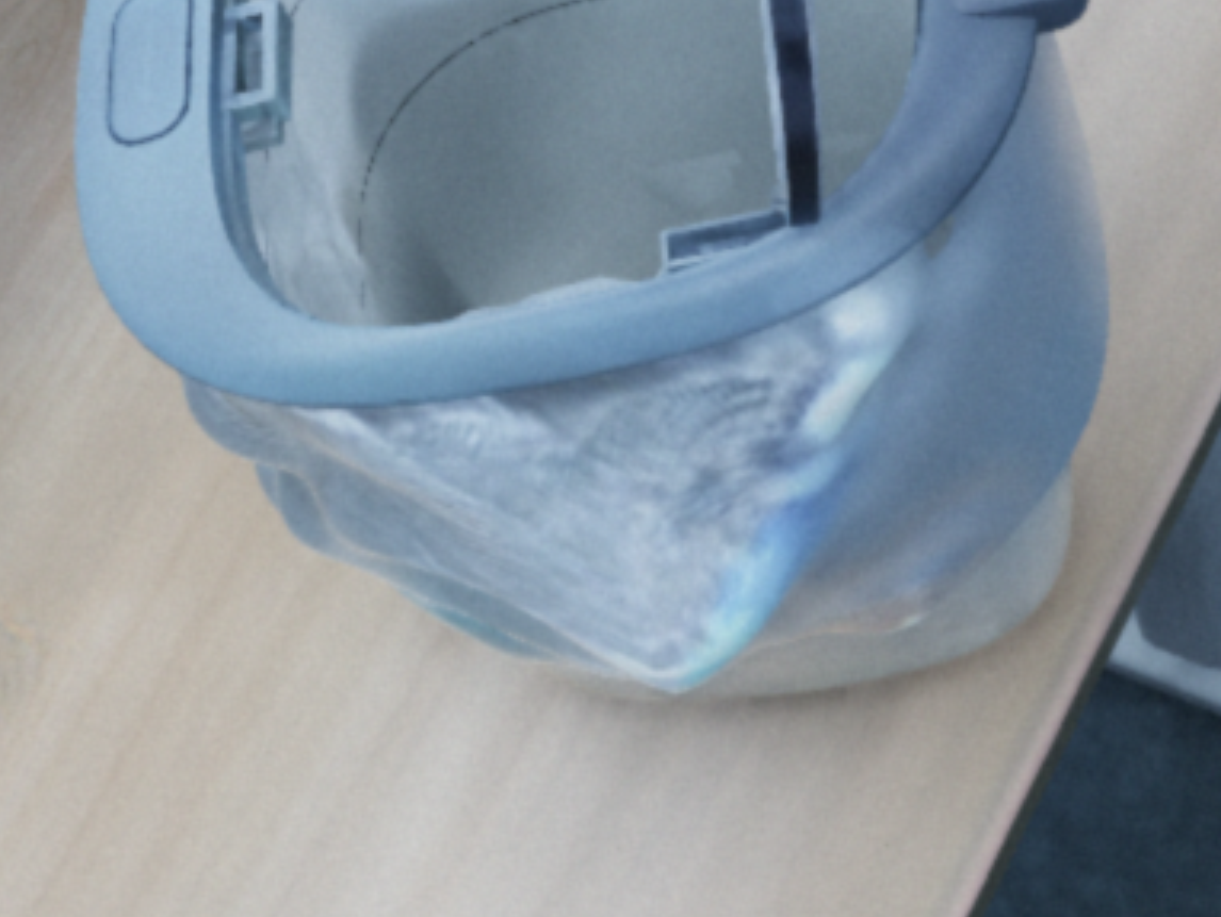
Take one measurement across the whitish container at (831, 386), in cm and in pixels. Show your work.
Real size ~ 18.8 cm
Opposite edges: (364, 571), (1108, 277)
Size in pixels = sqrt((1108 - 364)**2 + (571 - 277)**2) = 800 px
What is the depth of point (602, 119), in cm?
67.9
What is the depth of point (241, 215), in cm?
50.0
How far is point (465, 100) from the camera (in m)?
0.66
